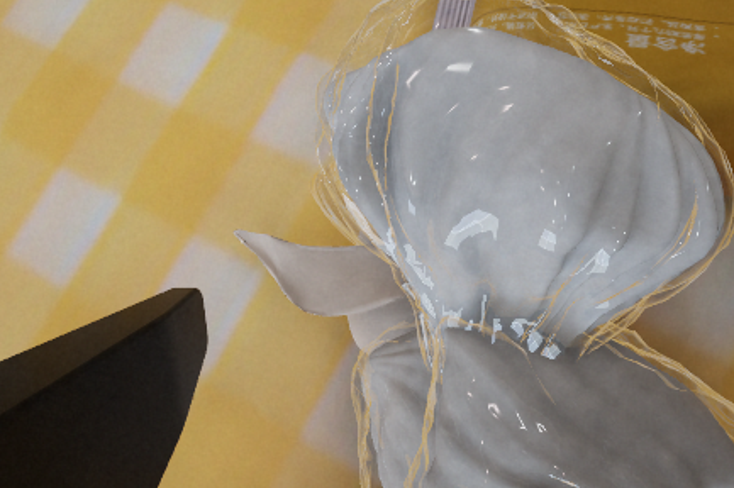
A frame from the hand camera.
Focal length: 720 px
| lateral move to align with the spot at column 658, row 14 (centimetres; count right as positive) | 4.2 |
